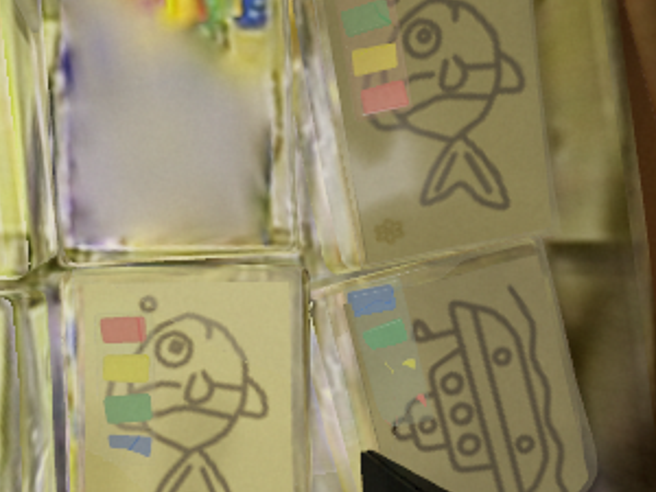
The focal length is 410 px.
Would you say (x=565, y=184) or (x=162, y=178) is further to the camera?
(x=565, y=184)

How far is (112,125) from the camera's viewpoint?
0.156 metres

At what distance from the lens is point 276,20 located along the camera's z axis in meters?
0.176

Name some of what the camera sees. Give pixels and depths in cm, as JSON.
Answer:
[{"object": "ship card", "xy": [466, 418], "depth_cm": 19.7}]

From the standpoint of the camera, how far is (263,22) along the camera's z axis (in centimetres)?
17.5

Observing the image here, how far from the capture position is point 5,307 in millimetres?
129

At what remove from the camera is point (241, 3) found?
0.564 ft

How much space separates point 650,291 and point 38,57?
0.275 meters

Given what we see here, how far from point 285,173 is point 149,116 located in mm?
62

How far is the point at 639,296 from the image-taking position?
7.46 inches

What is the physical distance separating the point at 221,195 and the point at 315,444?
0.141 meters

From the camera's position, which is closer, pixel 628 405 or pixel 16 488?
pixel 16 488

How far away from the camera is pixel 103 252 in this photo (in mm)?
155

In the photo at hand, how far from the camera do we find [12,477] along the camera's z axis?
129 millimetres

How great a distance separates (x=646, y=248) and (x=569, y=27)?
8.5cm

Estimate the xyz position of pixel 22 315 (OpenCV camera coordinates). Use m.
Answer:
(-0.130, 0.030, 0.142)

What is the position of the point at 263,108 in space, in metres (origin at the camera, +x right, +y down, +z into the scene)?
(-0.031, -0.058, 0.175)
